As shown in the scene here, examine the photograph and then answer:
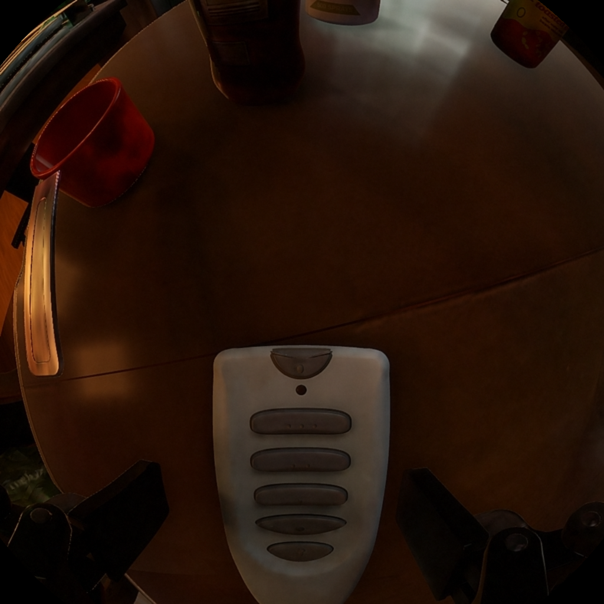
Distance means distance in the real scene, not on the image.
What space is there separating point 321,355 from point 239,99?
111 mm

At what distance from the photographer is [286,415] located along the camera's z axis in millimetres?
63

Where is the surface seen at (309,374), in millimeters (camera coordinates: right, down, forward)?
(2, 19, 66)

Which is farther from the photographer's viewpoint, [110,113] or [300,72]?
[300,72]

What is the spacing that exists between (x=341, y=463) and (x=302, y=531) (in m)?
0.03

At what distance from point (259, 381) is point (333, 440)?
0.03 meters

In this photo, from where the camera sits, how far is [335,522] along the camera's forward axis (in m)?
0.06

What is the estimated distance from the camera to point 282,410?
6.4 centimetres

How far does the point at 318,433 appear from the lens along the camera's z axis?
0.06 m

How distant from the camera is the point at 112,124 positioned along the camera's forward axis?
6.2cm

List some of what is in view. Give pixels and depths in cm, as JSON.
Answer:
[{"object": "white remote", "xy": [312, 503], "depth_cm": 5.6}, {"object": "red cup", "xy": [69, 161], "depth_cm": 5.6}]

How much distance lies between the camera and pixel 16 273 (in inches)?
33.98

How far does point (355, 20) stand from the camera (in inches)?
3.89

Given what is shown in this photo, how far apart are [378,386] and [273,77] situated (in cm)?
11.8

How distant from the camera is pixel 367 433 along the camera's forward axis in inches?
2.42

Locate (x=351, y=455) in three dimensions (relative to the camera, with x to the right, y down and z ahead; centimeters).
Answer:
(1.3, 4.0, 6.1)

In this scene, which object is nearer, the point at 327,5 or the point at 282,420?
the point at 282,420
